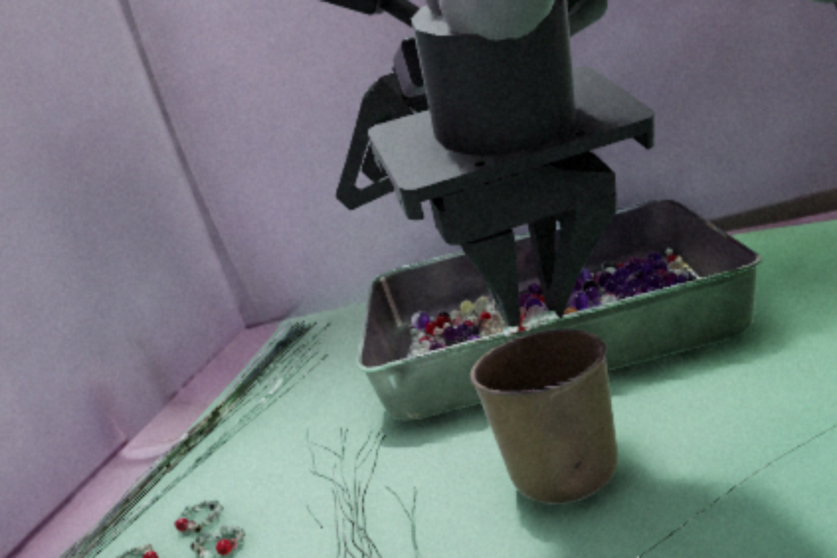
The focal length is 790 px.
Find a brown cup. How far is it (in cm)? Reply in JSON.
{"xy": [523, 400], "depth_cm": 34.7}
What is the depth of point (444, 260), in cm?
64.3
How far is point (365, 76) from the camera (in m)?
0.661
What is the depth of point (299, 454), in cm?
49.2
